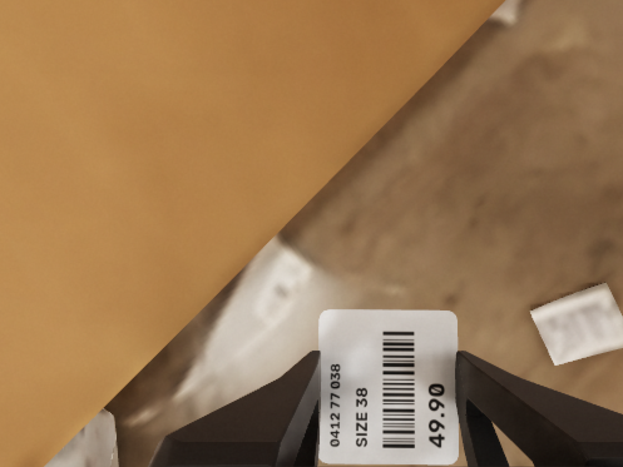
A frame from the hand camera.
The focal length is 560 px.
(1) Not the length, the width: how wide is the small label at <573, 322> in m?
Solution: 0.040 m.
